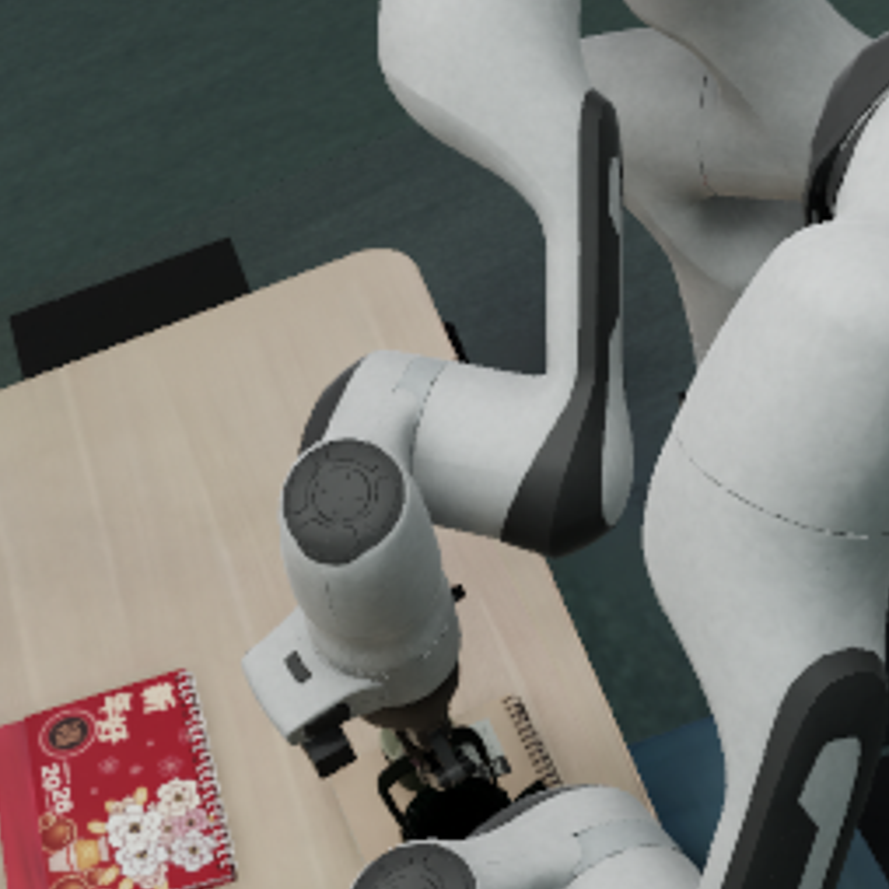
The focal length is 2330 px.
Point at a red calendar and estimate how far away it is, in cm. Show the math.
Location: (68, 799)
Edge pixels: (0, 839), (216, 774)
Size in pixels = sqrt((216 - 0)^2 + (839 - 774)^2) = 226 px
True size: about 17.5 cm
Distance from the camera = focal length * true size / size in pixels = 2330 * 17.5 / 226 = 180.4 cm
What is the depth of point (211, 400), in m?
2.08
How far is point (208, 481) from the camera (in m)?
2.02
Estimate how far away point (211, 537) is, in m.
1.97
